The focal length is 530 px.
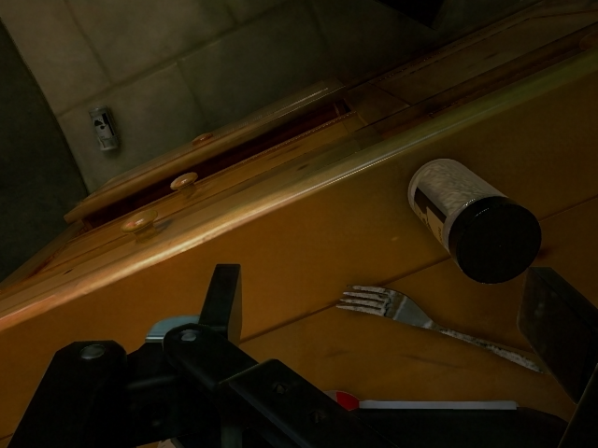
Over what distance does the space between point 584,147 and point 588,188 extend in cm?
2.9

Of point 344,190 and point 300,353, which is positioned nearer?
point 344,190

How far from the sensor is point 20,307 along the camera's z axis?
1.294 feet

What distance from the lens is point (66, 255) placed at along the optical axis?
79.5 centimetres

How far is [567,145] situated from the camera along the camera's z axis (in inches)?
13.51

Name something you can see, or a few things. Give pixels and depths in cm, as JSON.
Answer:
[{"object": "spice jar", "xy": [107, 133], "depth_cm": 118.1}, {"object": "fork", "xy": [407, 313], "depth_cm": 37.7}]

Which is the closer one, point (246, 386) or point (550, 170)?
point (246, 386)

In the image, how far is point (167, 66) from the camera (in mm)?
1176

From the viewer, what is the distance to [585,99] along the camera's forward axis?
334 mm

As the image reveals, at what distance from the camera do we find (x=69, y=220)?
92.1 cm

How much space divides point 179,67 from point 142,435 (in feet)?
3.807

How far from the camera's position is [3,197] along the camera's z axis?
1.264 meters

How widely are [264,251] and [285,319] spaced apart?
0.055 m

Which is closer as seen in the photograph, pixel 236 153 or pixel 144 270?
pixel 144 270

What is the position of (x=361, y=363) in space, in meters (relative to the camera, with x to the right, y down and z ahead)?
(0.047, 0.105, 0.396)

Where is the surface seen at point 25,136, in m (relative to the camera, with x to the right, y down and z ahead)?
(-0.631, -0.202, 1.217)

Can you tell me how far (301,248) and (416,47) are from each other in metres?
0.935

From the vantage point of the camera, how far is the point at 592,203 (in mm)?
356
